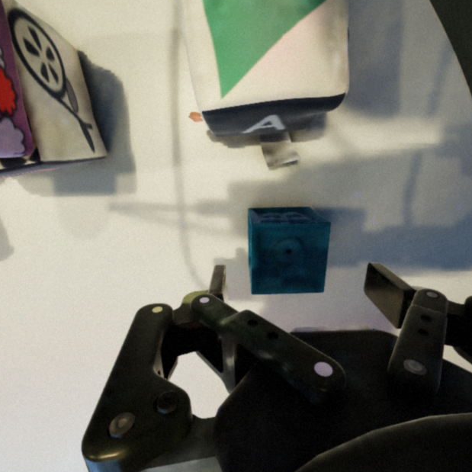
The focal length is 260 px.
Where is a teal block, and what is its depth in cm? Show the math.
Location: (292, 244)
Edges: (248, 250), (327, 250)
Apparent size = 327 - 248 = 79 px
Physical size ~ 5.5 cm
Distance = focal length * physical size / apparent size = 260 * 5.5 / 79 = 18.1 cm
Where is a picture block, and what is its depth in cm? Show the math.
Location: (278, 51)
Edges: (187, 60), (348, 60)
Apparent size = 348 - 187 = 161 px
Physical size ~ 7.6 cm
Distance = focal length * physical size / apparent size = 260 * 7.6 / 161 = 12.3 cm
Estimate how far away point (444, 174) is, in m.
0.221
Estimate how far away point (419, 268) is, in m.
0.251
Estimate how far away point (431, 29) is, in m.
0.186
